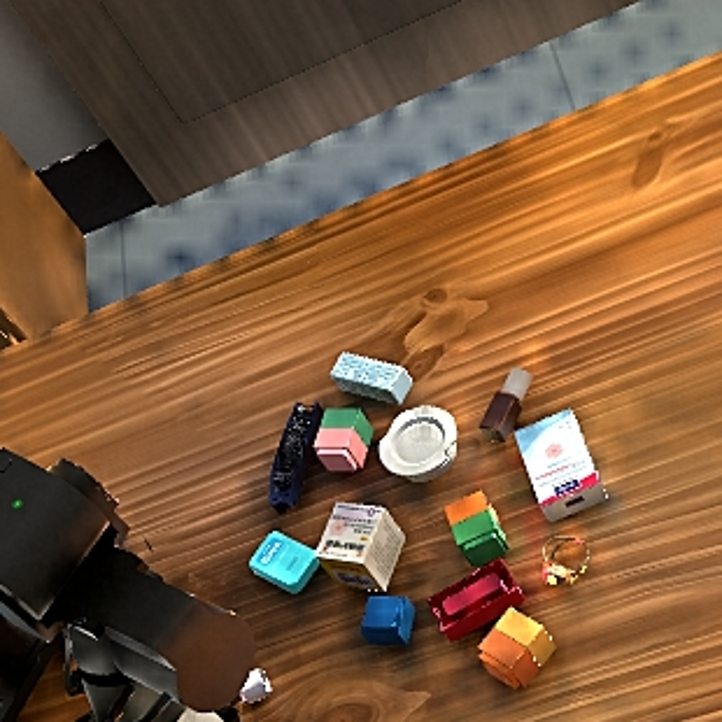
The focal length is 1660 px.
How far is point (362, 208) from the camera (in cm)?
155.4
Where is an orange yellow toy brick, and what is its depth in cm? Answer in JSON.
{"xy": [520, 639], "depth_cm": 117.1}
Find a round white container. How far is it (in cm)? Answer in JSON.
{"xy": [404, 448], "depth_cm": 133.9}
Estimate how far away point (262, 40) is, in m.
2.653
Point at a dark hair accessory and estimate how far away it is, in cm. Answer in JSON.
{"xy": [294, 471], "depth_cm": 138.0}
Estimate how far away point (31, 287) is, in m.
2.637
